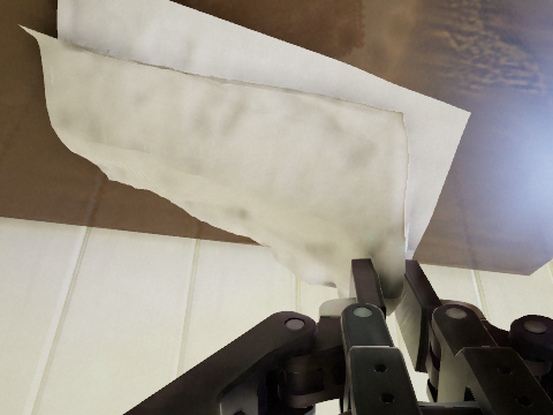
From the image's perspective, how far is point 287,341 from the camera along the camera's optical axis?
11.1 centimetres

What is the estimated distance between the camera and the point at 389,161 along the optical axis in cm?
15.8

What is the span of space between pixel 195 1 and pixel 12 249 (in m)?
0.25

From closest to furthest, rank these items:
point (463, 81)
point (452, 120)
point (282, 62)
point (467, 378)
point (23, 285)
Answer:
point (467, 378), point (452, 120), point (282, 62), point (463, 81), point (23, 285)

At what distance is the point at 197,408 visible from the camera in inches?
3.56

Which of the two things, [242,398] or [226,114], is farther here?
[226,114]

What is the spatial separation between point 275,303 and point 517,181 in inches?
7.68

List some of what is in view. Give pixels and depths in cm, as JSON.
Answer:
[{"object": "white folded cloth", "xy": [224, 151], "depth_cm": 18.3}]

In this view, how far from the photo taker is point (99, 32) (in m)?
0.19

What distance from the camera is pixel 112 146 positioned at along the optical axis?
21.1 cm

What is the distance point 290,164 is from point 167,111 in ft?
0.18

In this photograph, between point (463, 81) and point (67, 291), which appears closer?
point (463, 81)

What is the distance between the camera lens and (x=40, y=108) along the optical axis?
255mm

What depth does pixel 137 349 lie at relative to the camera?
0.33m

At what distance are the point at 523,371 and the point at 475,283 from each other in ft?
1.15

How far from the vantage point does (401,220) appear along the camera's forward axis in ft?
0.52

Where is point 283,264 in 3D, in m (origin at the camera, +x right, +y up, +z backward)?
(0.004, -0.026, -0.217)

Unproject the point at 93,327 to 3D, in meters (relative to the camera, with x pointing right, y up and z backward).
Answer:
(-0.126, -0.083, -0.335)
